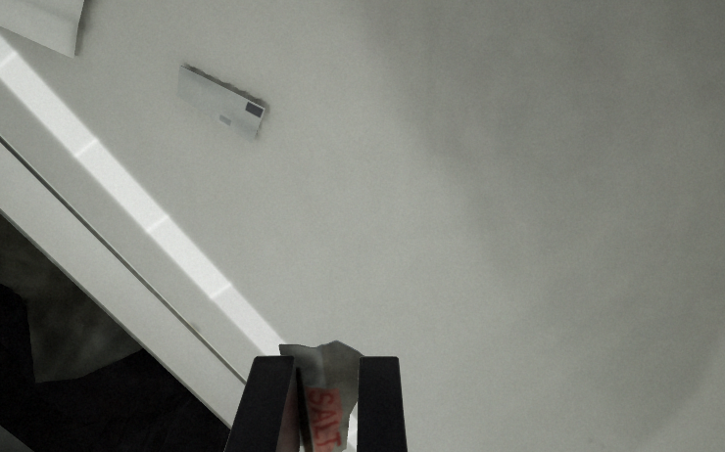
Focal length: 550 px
distance camera the small paper packet seen at (323, 401)
Round it.
=> Roughly 10 centimetres.
Does the spot at (559, 405) appear closer to the camera than the small flat rectangle seen at (215, 106) in this picture? Reply YES or NO.
=> NO
Which has more distance from the camera: the spot at (506, 92) or the spot at (103, 444)?
=> The spot at (103, 444) sits farther back.
What's the distance from my viewpoint to the spot at (706, 152)? Round it.
=> Roughly 16 centimetres from the viewpoint.
Hey, which is nearer the camera, the spot at (581, 377) or the spot at (477, 215)?
=> That's the spot at (477, 215).
Check whether the distance from the camera to the spot at (406, 155) exceeds 10 centimetres. Reply YES or NO.
=> YES
Measure the straight-line distance from the small paper packet seen at (323, 401) to the small flat rectangle seen at (215, 106). Round it.
=> Close to 9 centimetres.
